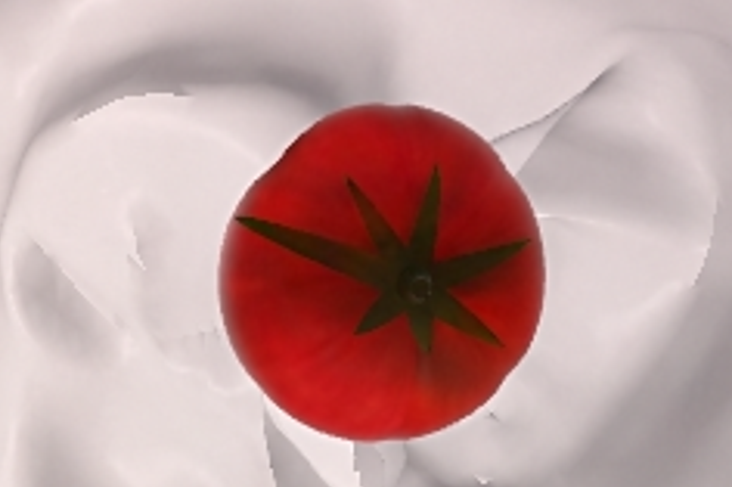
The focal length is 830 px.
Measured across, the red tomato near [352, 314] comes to 7.4 cm.
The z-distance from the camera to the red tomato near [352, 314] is 16.7 cm.
